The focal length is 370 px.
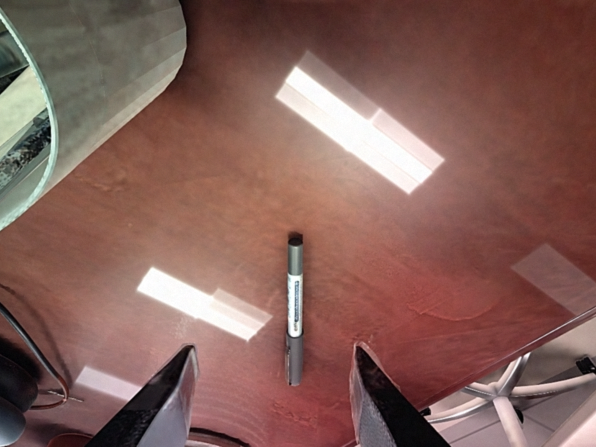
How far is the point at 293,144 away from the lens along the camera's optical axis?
178mm

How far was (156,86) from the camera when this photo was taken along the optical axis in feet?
0.426

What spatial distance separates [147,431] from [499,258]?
0.206m

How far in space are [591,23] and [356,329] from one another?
20.4 cm

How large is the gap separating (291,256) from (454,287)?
0.350 feet

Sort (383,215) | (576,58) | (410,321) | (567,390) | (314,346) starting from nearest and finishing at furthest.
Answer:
(576,58) < (383,215) < (410,321) < (314,346) < (567,390)

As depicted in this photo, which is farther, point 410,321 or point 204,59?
point 410,321

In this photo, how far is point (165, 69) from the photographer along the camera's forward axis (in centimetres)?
13.1

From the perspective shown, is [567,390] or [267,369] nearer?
[267,369]

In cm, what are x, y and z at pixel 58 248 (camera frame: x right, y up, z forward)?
(-14.6, -1.5, 22.4)

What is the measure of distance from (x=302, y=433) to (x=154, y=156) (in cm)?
29.2

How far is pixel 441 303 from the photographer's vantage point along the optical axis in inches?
9.35

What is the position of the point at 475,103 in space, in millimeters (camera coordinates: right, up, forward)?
(80, 54, 163)

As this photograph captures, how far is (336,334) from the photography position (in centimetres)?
26.0

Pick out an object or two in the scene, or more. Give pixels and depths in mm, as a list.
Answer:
- black cable [30,341]: 249 mm

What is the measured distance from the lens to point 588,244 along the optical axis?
0.675ft

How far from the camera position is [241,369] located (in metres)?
0.290

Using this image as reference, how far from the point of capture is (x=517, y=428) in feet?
4.008
